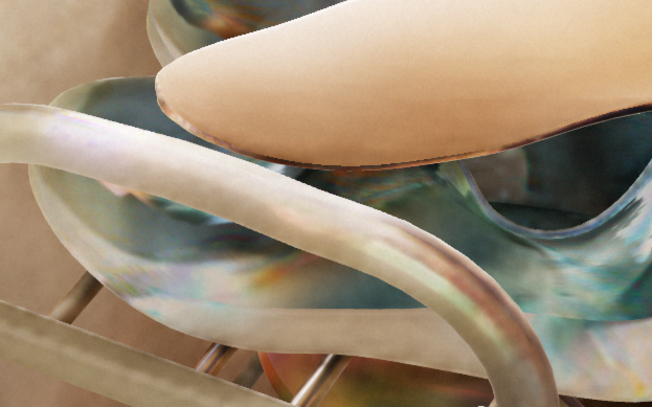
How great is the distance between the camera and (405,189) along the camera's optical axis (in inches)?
29.98

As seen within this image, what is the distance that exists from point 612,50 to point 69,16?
9.02 inches

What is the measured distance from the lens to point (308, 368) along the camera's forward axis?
0.980 meters

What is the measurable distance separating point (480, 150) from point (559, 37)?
1.85 inches

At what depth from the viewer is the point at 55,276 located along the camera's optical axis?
0.943m

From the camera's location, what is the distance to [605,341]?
0.779m

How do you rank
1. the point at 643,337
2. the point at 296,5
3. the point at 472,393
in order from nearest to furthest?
the point at 643,337 → the point at 296,5 → the point at 472,393

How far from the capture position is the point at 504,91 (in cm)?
75.0

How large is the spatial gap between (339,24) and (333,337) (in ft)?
0.356

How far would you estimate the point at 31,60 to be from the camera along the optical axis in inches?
34.38

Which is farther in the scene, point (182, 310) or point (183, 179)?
point (182, 310)

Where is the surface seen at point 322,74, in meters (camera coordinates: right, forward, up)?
(-0.001, 0.749, 0.040)

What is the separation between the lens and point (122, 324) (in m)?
1.013

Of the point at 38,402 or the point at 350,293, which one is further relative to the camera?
the point at 38,402

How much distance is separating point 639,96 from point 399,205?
0.274ft

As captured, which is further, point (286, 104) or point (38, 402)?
point (38, 402)

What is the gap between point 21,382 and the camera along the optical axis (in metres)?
0.942

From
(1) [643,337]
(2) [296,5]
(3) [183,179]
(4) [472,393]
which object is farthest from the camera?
(4) [472,393]

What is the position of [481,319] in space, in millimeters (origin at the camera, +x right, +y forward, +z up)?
(46, 700, -34)

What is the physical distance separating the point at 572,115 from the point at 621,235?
0.142 feet

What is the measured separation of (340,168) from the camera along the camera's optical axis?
0.743 m

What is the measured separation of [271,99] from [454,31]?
64mm

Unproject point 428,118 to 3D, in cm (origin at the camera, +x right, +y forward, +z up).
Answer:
(3.2, 74.4, 2.6)
